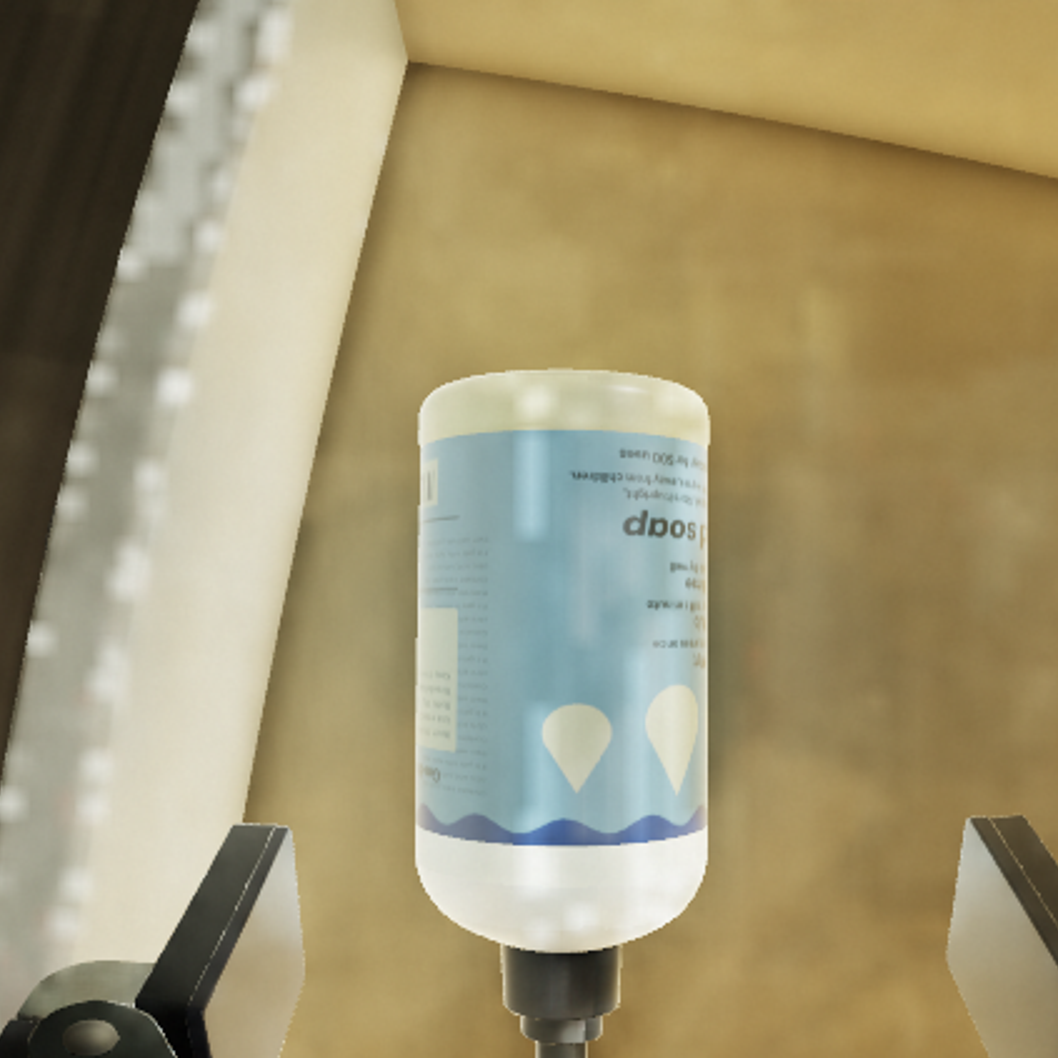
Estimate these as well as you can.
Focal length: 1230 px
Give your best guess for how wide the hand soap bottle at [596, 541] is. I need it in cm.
about 6.3 cm
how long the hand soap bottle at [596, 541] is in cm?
about 12.3 cm
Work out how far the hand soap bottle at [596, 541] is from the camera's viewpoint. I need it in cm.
about 25.1 cm
